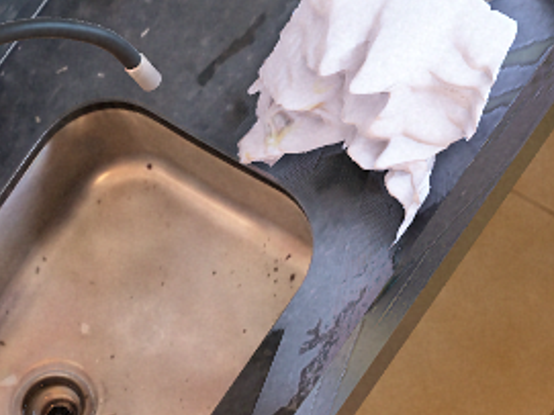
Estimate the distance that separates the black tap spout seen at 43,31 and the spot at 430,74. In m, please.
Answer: 0.41
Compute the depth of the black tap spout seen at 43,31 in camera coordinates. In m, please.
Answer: 4.24
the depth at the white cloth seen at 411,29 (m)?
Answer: 4.38
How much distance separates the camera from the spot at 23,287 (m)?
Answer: 4.60
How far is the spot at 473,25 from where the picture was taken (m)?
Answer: 4.39
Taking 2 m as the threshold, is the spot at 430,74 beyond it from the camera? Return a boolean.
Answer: true
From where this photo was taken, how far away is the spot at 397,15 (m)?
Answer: 4.40
